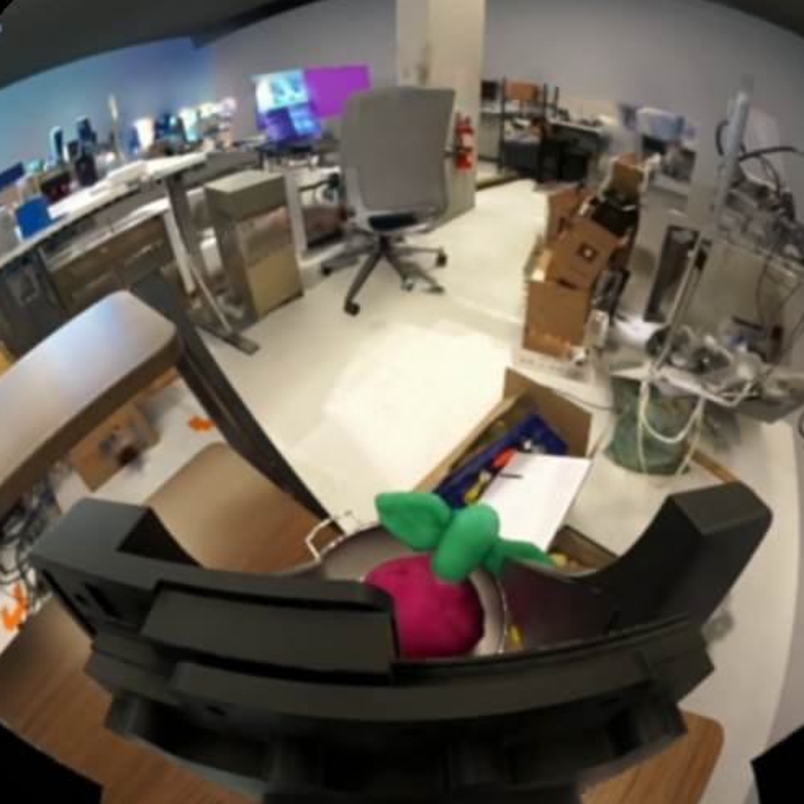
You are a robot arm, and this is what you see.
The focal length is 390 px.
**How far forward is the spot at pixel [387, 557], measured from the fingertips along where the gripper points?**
approx. 4.5cm

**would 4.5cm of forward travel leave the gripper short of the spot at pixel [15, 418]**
no

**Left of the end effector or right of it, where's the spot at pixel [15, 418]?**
left

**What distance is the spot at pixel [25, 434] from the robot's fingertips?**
approx. 22.2cm

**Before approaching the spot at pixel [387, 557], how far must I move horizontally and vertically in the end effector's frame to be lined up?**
left: 1.5cm / down: 4.4cm

